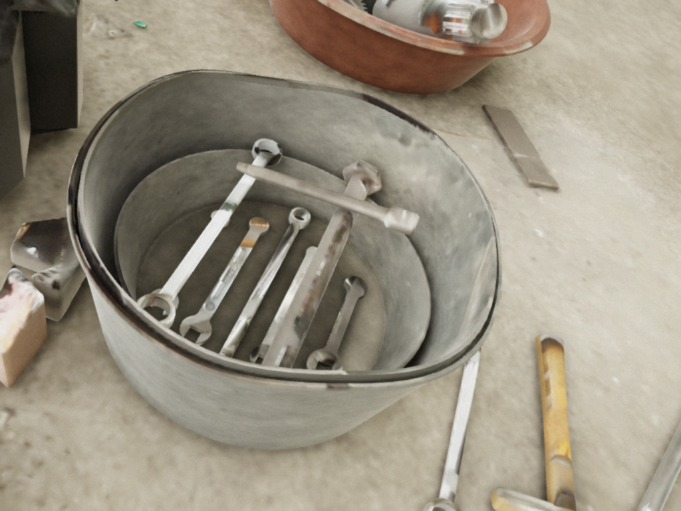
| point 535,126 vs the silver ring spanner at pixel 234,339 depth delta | 17 in. |
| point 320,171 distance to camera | 25 in. |
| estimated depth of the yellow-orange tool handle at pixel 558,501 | 21 in. |
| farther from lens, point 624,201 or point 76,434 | Point 624,201. |
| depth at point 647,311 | 30 in. |
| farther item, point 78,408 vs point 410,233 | Point 410,233. |
